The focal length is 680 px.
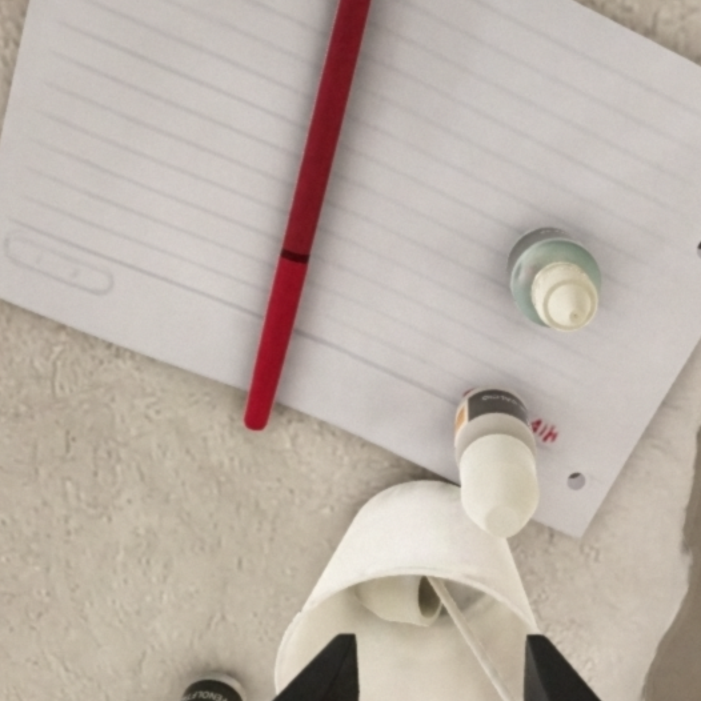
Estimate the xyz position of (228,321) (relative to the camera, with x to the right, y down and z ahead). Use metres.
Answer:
(-0.034, -0.008, 0.205)

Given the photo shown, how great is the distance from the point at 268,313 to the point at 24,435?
0.10 meters

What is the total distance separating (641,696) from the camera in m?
0.24

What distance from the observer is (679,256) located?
0.18 m

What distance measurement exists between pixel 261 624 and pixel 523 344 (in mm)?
136

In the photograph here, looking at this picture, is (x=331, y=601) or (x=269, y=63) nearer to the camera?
(x=269, y=63)

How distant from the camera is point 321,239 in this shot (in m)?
0.19

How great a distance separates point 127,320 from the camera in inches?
8.27

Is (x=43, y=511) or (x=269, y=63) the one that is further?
(x=43, y=511)

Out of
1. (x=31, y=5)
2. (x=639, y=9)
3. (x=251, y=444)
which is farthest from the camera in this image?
(x=251, y=444)

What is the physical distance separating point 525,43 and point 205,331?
119mm

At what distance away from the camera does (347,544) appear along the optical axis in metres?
0.19

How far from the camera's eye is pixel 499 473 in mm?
151

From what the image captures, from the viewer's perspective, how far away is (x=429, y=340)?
19.7cm

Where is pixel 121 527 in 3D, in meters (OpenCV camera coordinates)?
(-0.074, 0.059, 0.237)

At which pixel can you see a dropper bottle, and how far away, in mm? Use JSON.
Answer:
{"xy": [544, 273], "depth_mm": 149}

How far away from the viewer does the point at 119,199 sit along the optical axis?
200mm

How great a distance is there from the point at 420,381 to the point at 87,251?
10.1 centimetres
